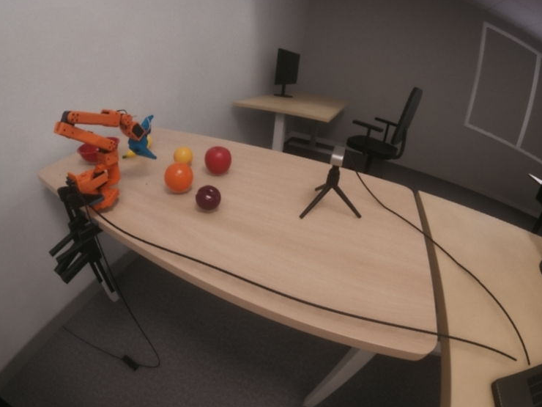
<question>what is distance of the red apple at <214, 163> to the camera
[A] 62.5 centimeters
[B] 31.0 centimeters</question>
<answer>A</answer>
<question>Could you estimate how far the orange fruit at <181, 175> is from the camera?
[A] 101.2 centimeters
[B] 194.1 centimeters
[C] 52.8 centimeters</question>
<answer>C</answer>
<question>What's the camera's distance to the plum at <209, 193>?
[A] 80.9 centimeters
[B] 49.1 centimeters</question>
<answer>B</answer>
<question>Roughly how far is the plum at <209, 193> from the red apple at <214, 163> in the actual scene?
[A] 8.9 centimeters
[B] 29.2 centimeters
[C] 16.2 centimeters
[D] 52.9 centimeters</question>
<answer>C</answer>
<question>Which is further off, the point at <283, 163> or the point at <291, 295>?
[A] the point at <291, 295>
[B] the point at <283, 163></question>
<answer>B</answer>
